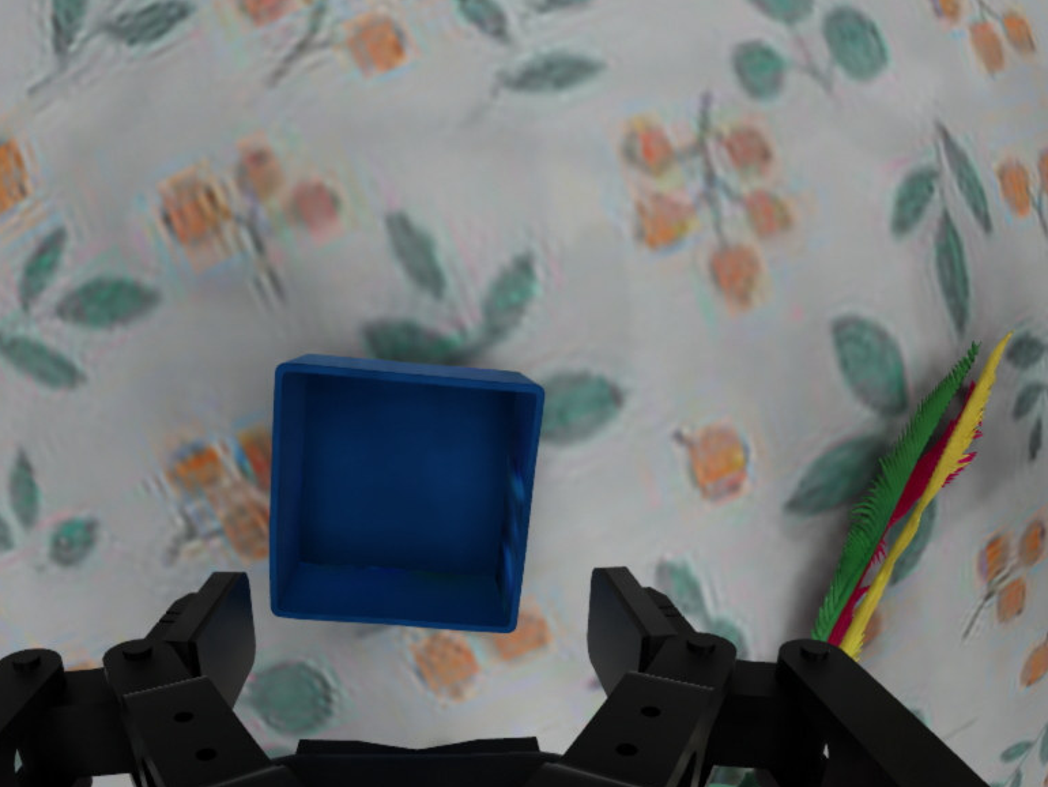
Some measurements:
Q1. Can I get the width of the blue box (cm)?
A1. 6.1 cm

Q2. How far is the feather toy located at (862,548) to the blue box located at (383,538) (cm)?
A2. 15.7 cm

